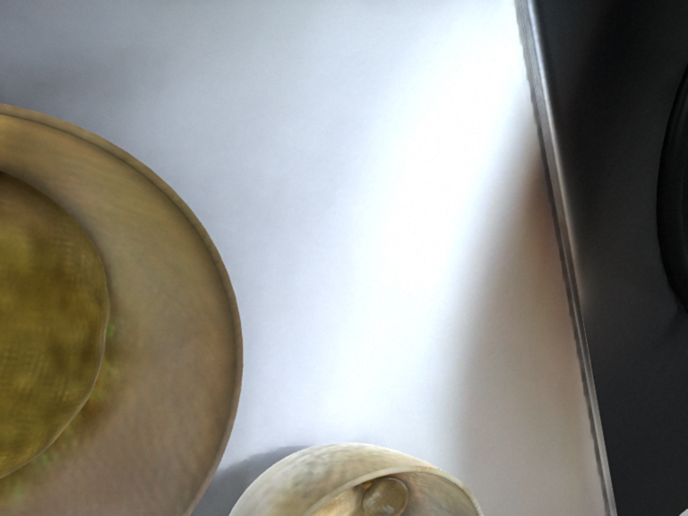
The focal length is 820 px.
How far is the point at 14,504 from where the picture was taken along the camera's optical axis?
246 mm

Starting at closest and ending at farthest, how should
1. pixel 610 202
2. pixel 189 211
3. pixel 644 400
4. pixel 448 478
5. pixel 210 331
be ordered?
pixel 189 211 < pixel 210 331 < pixel 448 478 < pixel 610 202 < pixel 644 400

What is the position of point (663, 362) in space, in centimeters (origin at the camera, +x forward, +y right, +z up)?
(41.6, 16.1, -5.3)

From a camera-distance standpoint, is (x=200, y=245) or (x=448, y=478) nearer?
(x=200, y=245)

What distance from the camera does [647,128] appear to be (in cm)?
36.0

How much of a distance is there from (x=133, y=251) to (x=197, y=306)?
2.5cm

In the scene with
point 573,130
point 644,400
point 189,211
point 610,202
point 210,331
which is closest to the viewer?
point 189,211

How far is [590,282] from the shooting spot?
370mm

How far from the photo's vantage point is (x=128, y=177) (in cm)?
20.6

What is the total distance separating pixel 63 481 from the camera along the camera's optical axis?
25.0 centimetres

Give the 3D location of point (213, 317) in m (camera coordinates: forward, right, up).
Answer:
(0.228, -0.036, -0.017)

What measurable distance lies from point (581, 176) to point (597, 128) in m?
0.021

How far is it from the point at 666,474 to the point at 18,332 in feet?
1.188

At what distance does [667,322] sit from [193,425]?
26.5 cm

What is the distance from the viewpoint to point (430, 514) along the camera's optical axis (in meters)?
0.322

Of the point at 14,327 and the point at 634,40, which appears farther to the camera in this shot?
the point at 634,40

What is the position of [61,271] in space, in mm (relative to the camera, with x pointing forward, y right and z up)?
(229, -79, -4)

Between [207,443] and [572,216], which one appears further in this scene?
[572,216]

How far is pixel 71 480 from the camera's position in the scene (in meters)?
0.250

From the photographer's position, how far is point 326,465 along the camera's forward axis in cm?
27.5

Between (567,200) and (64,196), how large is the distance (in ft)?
0.684

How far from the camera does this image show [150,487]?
0.241 meters

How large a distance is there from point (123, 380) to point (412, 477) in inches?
4.82
